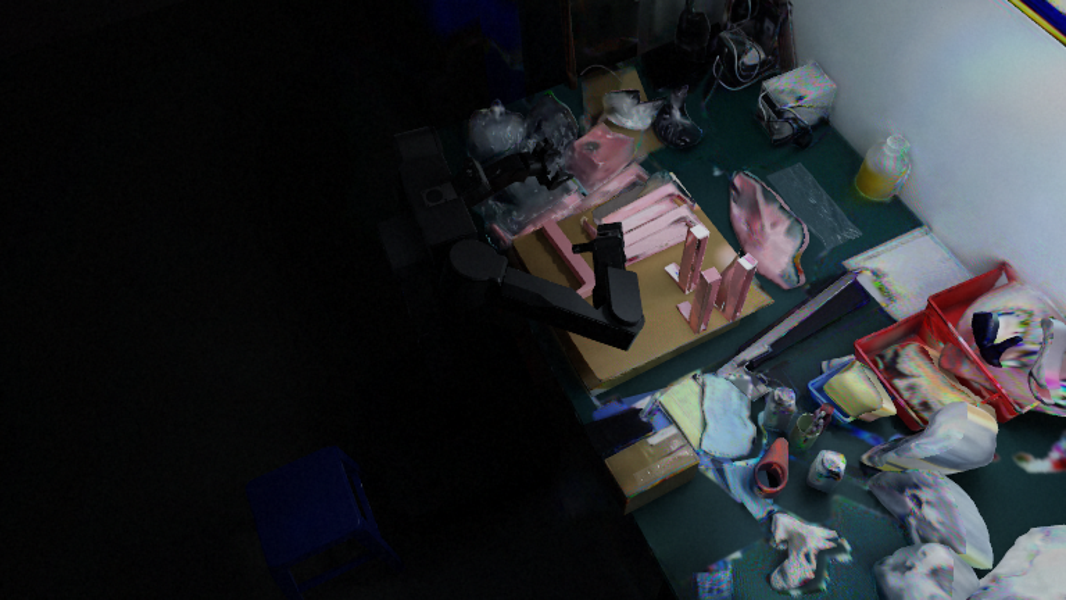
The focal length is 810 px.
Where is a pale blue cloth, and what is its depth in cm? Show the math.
Pixel: (722, 439)
Opposite edges: (724, 377), (729, 458)
Apparent size = √((729 - 724)² + (458 - 377)²) = 81 px
Physical size ≈ 23.2 cm
Distance from the camera = focal length × physical size / apparent size = 810 × 23.2 / 81 = 232.0 cm
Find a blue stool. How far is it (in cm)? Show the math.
Pixel: (300, 503)
Opposite edges: (295, 459), (339, 574)
Apparent size = √((339 - 295)² + (574 - 459)²) = 123 px
Physical size ≈ 40.9 cm
Distance from the camera = focal length × physical size / apparent size = 810 × 40.9 / 123 = 269.3 cm
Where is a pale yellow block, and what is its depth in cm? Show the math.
Pixel: (855, 377)
Opposite edges: (839, 372), (883, 416)
Apparent size = √((883 - 839)² + (416 - 372)²) = 62 px
Physical size ≈ 16.2 cm
Distance from the camera = focal length × physical size / apparent size = 810 × 16.2 / 62 = 211.6 cm
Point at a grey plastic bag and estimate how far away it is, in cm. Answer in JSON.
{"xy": [937, 447], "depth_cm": 195.2}
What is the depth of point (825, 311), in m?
2.38
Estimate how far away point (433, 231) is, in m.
1.84
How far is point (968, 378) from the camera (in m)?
2.19
